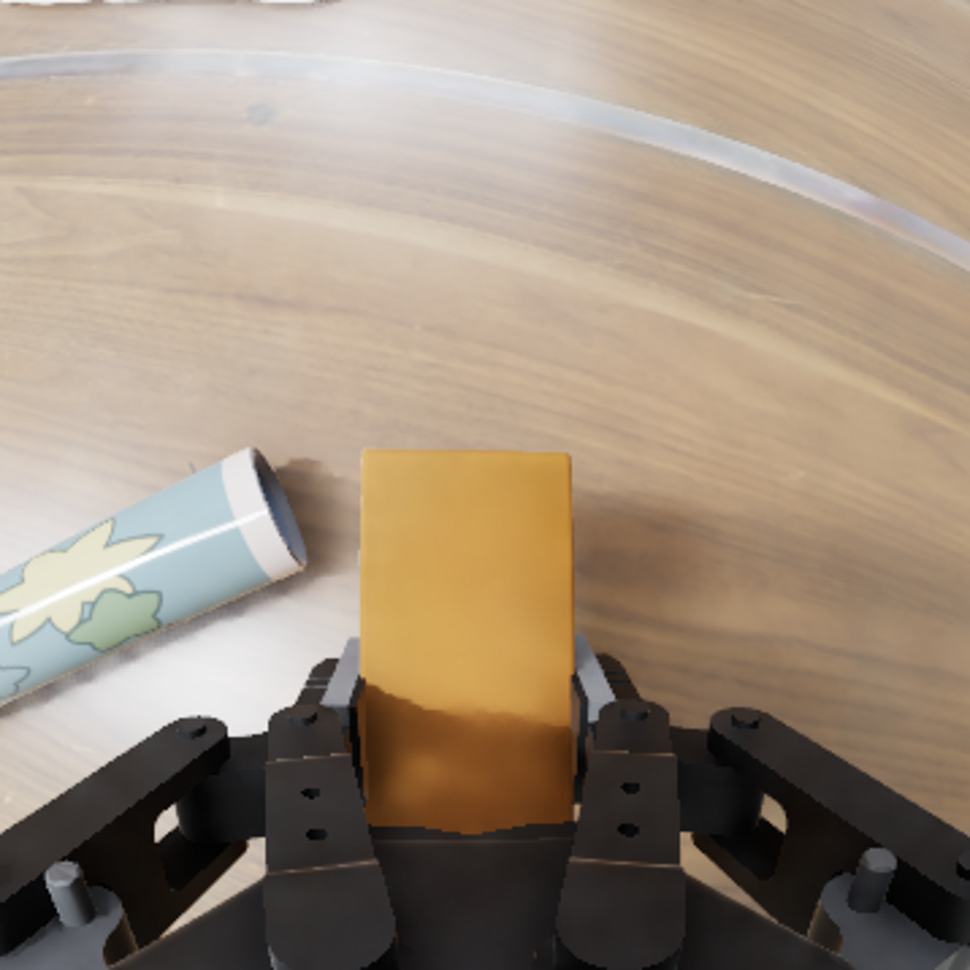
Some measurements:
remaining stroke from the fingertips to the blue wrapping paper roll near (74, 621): 4 cm
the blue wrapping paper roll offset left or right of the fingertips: 12 cm left
